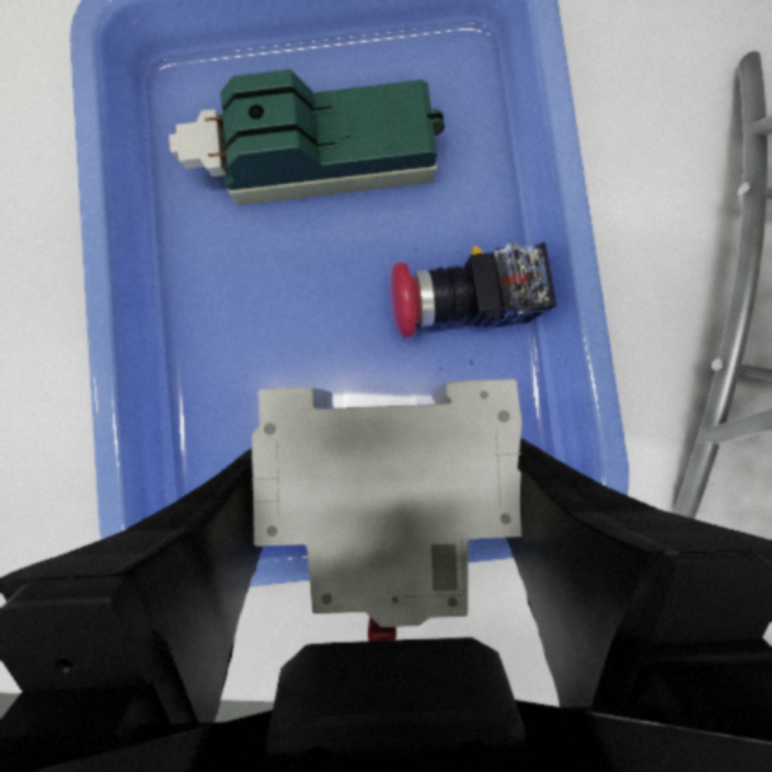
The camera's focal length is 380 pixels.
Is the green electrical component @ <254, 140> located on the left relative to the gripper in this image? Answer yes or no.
yes
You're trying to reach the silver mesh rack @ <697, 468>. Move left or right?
right
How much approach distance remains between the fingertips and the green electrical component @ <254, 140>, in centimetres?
11.0 cm
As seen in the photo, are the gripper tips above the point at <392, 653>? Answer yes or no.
yes
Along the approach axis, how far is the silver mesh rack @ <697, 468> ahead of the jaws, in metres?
0.059 m
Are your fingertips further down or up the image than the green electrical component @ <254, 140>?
down
